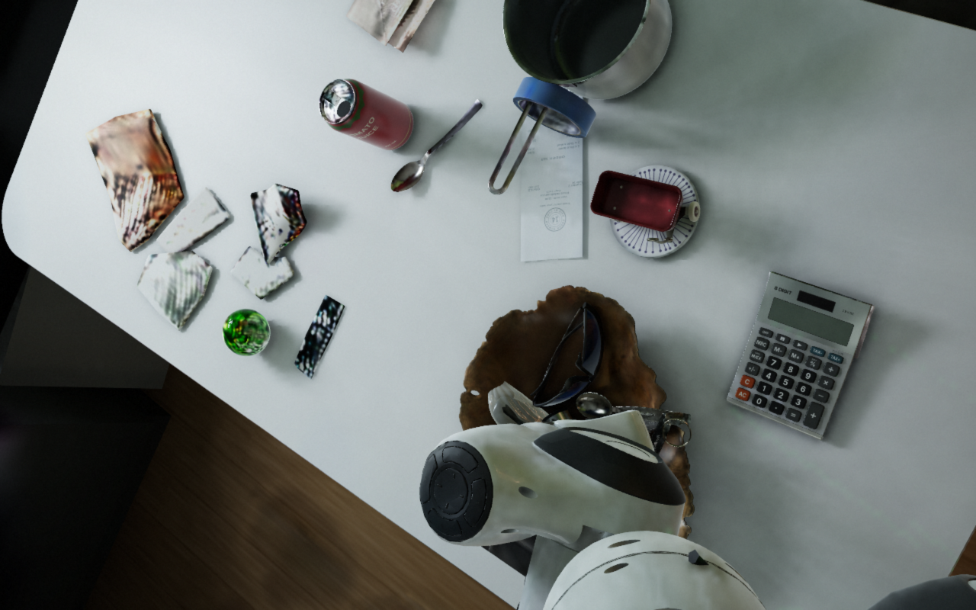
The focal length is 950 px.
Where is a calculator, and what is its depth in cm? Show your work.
Pixel: (794, 341)
Edges: (777, 422), (822, 288)
Size in pixels = √((822 - 777)² + (422 - 288)²) = 141 px
Physical size ≈ 14.2 cm
Depth = focal length · physical size / size in pixels = 950 · 14.2 / 141 = 95.7 cm
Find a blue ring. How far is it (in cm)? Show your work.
Pixel: (570, 110)
Edges: (517, 88), (591, 125)
Size in pixels = √((591 - 517)² + (125 - 88)²) = 83 px
Physical size ≈ 9.1 cm
Depth = focal length · physical size / size in pixels = 950 · 9.1 / 83 = 104.2 cm
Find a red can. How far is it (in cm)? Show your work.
Pixel: (386, 122)
Edges: (321, 94), (410, 135)
Size in pixels = √((410 - 321)² + (135 - 94)²) = 98 px
Physical size ≈ 12.7 cm
Depth = focal length · physical size / size in pixels = 950 · 12.7 / 98 = 123.1 cm
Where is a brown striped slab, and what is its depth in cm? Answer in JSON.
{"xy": [135, 158], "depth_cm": 146.1}
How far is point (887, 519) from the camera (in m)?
0.906
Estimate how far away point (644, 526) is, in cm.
62.7
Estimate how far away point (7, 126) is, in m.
2.020
